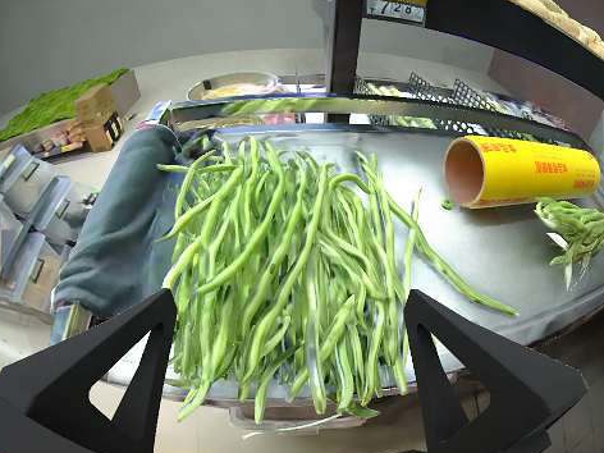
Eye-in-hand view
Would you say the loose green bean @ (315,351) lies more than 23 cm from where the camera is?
no
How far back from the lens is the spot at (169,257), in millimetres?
265
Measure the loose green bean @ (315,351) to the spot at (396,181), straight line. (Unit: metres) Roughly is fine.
0.25
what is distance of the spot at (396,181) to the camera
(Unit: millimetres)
346
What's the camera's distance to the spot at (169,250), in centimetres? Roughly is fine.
27
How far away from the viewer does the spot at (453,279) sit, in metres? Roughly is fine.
0.24
